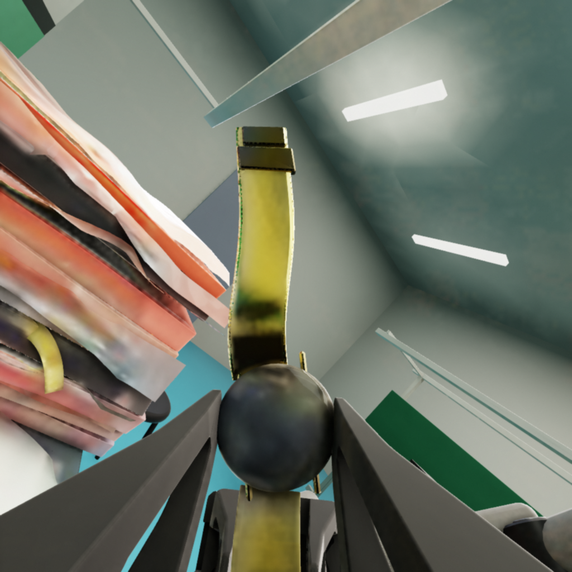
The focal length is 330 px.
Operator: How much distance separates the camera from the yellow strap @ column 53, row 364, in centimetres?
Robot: 36.1 cm.
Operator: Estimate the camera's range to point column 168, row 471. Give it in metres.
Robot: 0.064 m.
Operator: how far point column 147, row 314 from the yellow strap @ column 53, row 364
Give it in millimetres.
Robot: 108 mm.
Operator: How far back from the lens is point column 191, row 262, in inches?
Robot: 16.4 in.
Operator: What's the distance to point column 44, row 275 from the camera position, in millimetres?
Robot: 340 mm.
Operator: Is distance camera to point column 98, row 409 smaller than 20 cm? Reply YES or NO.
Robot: NO.
